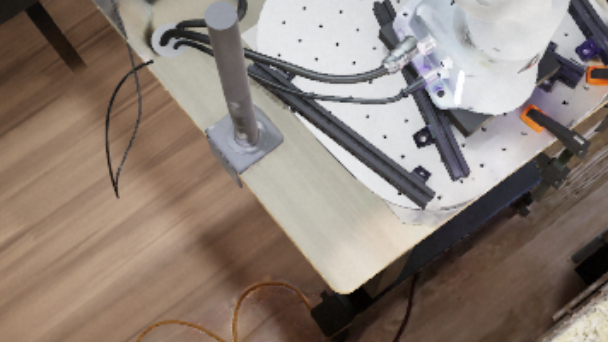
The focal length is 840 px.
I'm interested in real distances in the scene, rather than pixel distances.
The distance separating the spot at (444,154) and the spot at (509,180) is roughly 0.92 metres.
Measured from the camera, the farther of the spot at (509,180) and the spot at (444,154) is the spot at (509,180).
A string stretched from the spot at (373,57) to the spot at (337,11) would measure 0.10 metres.
